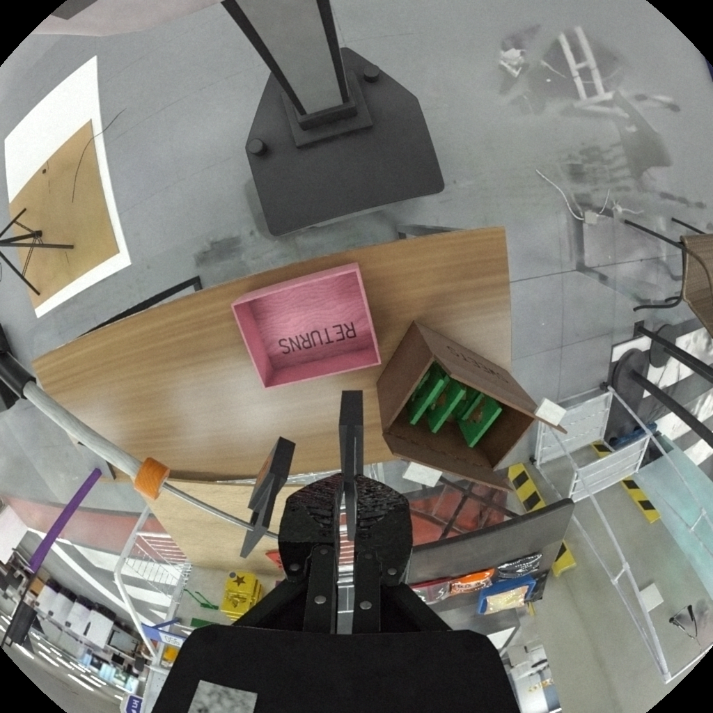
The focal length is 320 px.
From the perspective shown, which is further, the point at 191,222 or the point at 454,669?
the point at 191,222

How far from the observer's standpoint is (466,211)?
116.4cm

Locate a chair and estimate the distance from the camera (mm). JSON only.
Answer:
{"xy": [694, 287], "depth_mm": 879}

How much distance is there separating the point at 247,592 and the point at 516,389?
2.246 feet

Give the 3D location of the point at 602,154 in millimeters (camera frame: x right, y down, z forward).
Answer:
(1212, -996, 994)

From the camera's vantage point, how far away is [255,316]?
41.0 centimetres

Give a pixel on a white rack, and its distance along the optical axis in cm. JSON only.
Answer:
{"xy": [588, 425], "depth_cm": 153.4}

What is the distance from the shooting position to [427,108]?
98.5cm

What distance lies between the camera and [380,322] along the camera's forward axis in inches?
16.61

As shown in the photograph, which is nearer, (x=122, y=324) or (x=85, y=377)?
(x=122, y=324)

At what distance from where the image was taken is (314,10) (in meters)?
0.27

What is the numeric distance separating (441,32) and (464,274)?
136.8cm

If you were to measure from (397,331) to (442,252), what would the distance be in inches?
4.85

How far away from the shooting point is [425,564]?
98.4cm

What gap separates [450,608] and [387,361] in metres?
1.56

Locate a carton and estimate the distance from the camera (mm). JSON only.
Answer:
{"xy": [425, 446], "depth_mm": 364}

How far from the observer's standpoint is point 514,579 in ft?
3.49

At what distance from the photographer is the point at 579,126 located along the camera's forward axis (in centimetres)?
95.0

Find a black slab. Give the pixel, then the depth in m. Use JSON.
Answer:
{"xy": [349, 452], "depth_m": 0.197}

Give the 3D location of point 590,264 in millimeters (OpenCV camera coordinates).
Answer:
(1170, -457, 1234)
